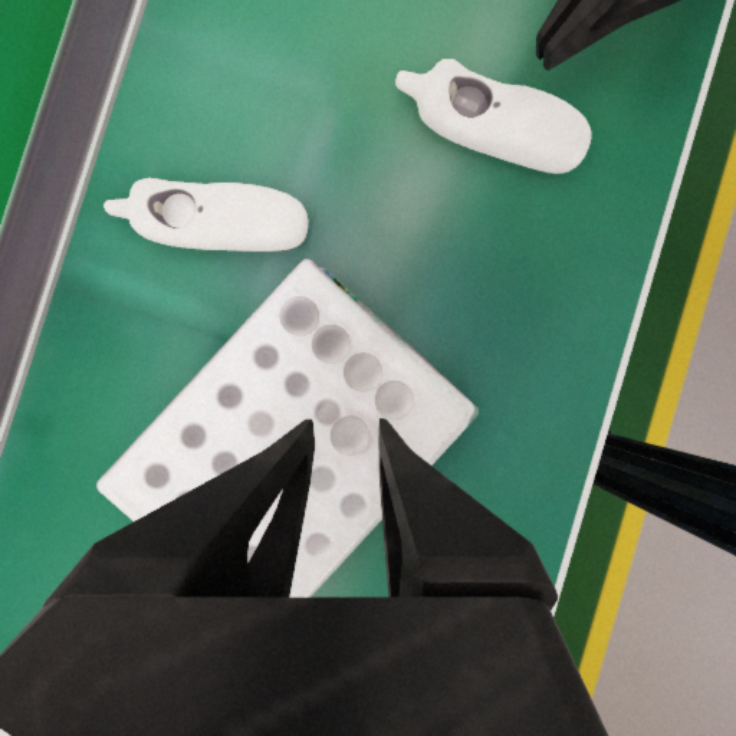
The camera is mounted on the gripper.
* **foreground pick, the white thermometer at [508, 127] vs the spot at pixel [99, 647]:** the spot at pixel [99, 647]
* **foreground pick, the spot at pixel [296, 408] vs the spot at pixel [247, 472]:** the spot at pixel [247, 472]
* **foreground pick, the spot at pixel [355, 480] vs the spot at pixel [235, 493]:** the spot at pixel [235, 493]
